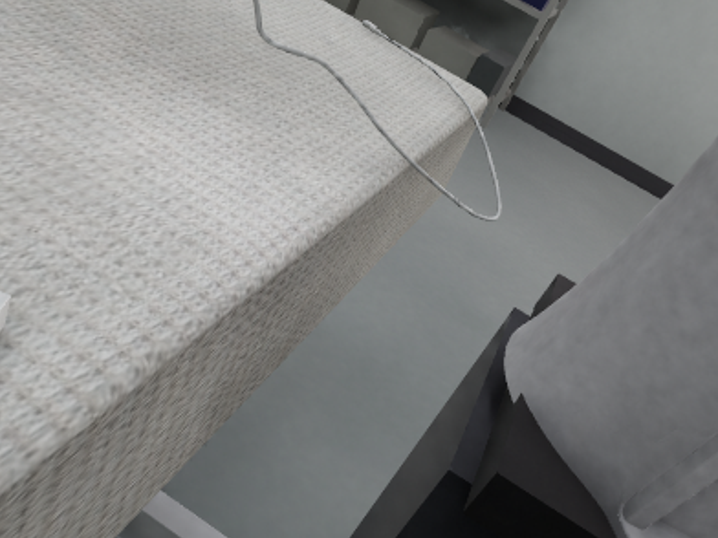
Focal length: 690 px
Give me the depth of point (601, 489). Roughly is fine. Close to 23 centimeters.
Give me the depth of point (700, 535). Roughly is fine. Close to 22 centimeters.
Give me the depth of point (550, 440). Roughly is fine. Close to 24 centimeters.
